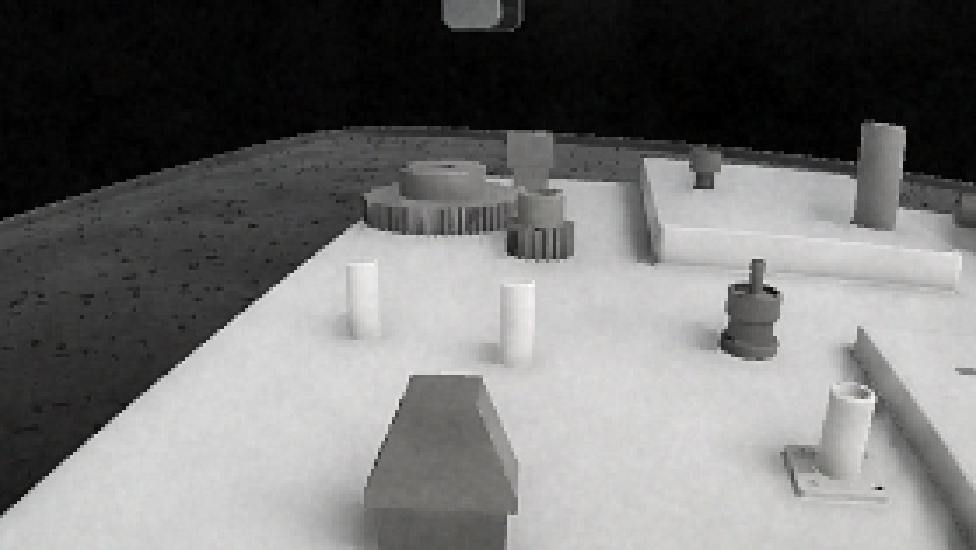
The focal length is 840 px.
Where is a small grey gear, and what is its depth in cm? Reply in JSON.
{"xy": [550, 239], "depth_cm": 26.0}
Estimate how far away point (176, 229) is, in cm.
35.1
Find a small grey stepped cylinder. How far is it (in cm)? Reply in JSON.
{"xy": [743, 324], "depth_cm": 18.2}
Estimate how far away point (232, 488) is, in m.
0.14
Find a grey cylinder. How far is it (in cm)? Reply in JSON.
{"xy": [879, 201], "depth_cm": 24.7}
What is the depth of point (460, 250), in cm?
27.6
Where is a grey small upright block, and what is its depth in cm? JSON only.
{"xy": [432, 509], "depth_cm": 11.4}
